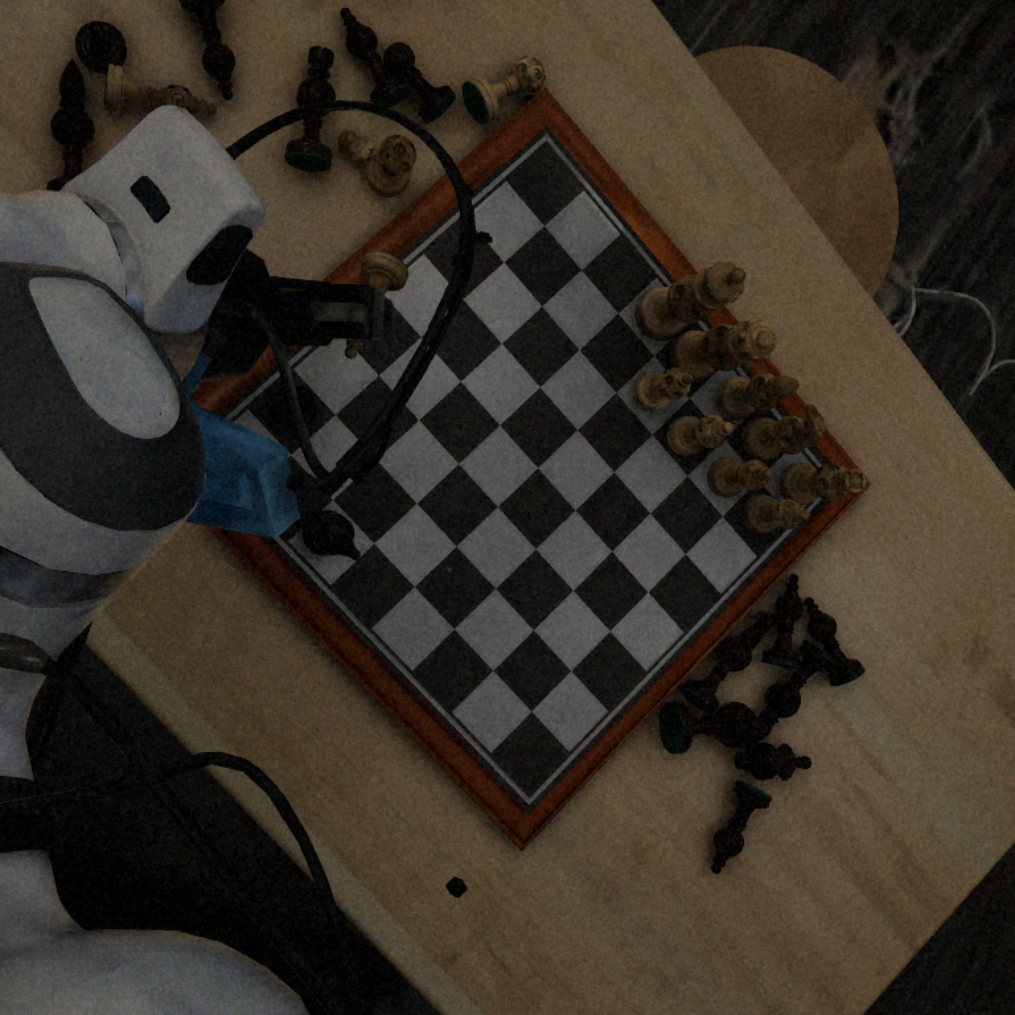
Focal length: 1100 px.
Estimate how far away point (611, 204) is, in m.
0.778
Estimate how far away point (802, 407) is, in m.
0.819
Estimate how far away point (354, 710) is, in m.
0.749
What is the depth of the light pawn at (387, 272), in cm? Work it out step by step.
Physical size: about 2.8 cm
Edge pixels: (363, 259), (405, 282)
Size in the image = sqrt((405 - 363)^2 + (282 - 259)^2) = 48 px
Distance = focal length * physical size / size in the image = 1100 * 2.8 / 48 = 64.2 cm
